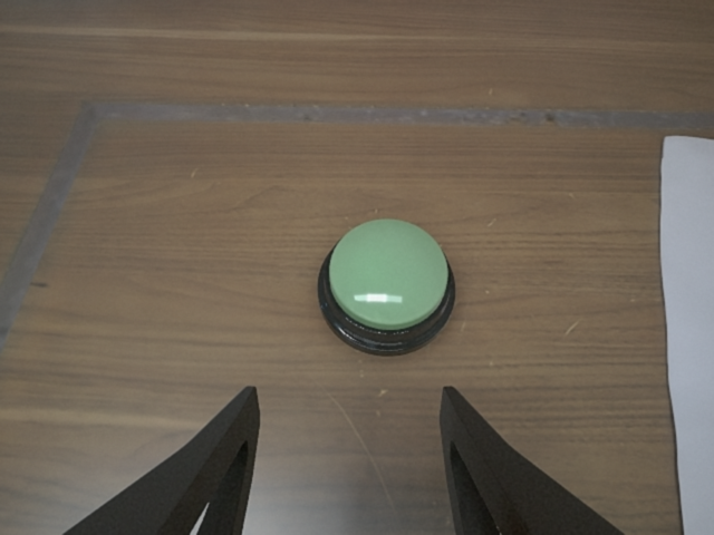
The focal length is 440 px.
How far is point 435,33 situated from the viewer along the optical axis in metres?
0.41

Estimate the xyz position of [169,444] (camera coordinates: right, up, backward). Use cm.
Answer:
(-10.6, -10.0, -25.0)

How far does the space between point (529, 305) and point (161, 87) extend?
13.62 inches

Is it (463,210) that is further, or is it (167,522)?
(463,210)

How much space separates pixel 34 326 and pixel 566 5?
1.728 feet

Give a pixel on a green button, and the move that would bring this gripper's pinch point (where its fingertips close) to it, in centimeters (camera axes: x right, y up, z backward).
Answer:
(403,299), offset (2.8, 2.2, -11.6)

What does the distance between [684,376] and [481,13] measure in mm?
357

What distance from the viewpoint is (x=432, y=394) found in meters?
0.26

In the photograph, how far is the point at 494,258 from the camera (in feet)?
1.00

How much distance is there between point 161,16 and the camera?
1.396 ft

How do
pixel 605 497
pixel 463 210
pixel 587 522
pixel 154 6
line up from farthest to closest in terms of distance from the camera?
pixel 154 6
pixel 463 210
pixel 605 497
pixel 587 522

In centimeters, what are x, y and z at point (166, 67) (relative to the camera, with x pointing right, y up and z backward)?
(-16.9, 17.7, -39.3)

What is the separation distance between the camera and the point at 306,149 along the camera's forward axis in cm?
34.9

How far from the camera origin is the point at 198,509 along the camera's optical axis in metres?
0.09

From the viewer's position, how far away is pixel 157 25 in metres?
0.42

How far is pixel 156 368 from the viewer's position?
0.885 ft

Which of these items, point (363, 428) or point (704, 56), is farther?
point (704, 56)

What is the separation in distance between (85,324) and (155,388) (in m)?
0.07
